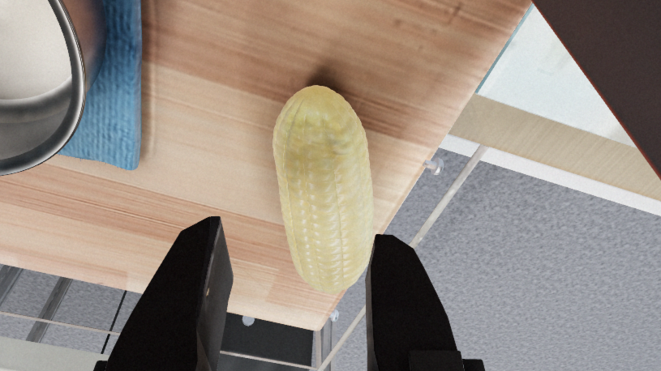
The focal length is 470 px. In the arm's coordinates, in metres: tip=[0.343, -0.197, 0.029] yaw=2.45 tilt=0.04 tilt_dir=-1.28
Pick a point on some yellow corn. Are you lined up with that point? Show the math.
Yellow corn: pixel (324, 179)
Where the gripper would land: (306, 196)
Gap right in the picture: about 0.006 m
Gap up in the picture: about 0.008 m
Picture right, in the arm's axes = (cos(yaw), sin(yaw)) = (cos(2.45), sin(2.45)) = (-0.770, 0.638)
Picture up, in the arm's axes = (-sin(yaw), cos(yaw)) = (-0.638, -0.770)
Move = gap right * picture right + gap up * picture up = 0.006 * (-0.770, 0.638) + 0.008 * (-0.638, -0.770) = (-0.010, -0.002) m
Goal = tip + move = (0.343, -0.197) + (-0.010, -0.002) = (0.333, -0.199) m
Length of the move = sqrt((-0.010)^2 + (-0.002)^2) = 0.010 m
Lined up (within 0.02 m)? 0.010 < 0.02, so yes
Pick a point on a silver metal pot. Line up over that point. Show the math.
Silver metal pot: pixel (30, 31)
Where the gripper would land: (306, 196)
Gap right in the picture: about -0.083 m
Gap up in the picture: about 0.042 m
Picture right, in the arm's axes = (cos(yaw), sin(yaw)) = (cos(2.45), sin(2.45)) = (-0.770, 0.638)
Picture up, in the arm's axes = (-sin(yaw), cos(yaw)) = (-0.638, -0.770)
Move = gap right * picture right + gap up * picture up = -0.083 * (-0.770, 0.638) + 0.042 * (-0.638, -0.770) = (0.037, -0.085) m
Goal = tip + move = (0.343, -0.197) + (0.037, -0.085) = (0.380, -0.282) m
Length of the move = sqrt(0.037^2 + (-0.085)^2) = 0.093 m
Lined up before moving (within 0.02 m)? 0.093 >= 0.02, so no
